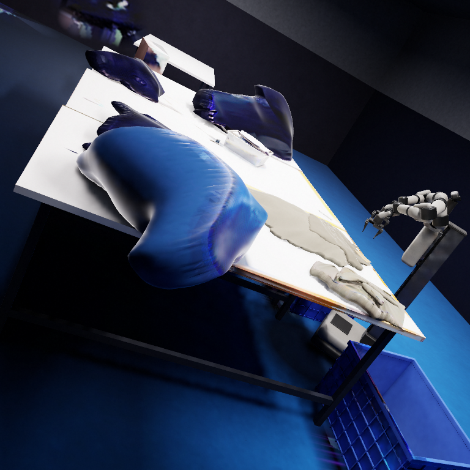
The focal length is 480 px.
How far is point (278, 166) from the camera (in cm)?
408.4
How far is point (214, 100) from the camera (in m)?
4.101
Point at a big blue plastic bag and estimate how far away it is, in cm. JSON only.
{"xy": [245, 217], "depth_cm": 187.1}
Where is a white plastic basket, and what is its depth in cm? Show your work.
Location: (242, 150)
Endpoints: (227, 135), (266, 160)
Apparent span = √((266 - 227)² + (160 - 135)²) = 46 px
Actual span ≈ 37.6 cm
Distance from the camera = focal length · actual span / apparent span = 480 · 37.6 / 46 = 392.3 cm
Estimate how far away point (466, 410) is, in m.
3.826
